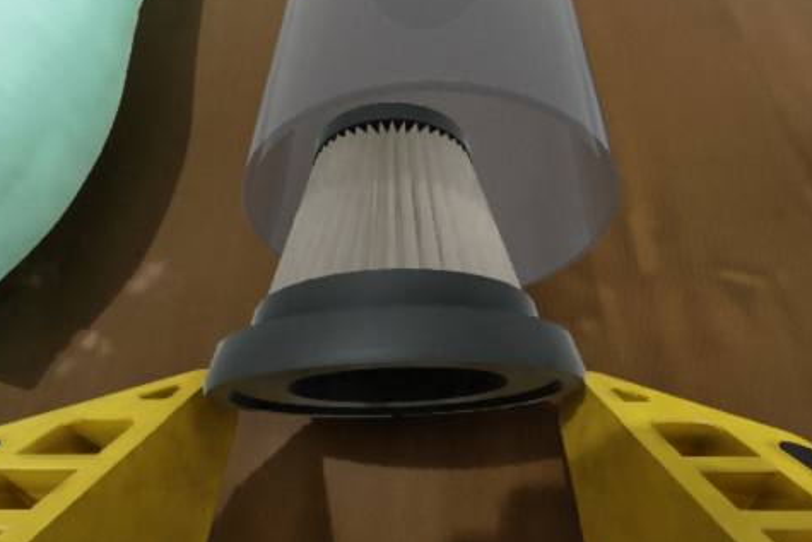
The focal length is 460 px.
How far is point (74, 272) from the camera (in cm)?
14.9
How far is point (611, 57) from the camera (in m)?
0.181
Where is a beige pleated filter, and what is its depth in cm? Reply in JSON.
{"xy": [438, 327], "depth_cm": 6.1}
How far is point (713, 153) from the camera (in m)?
0.162
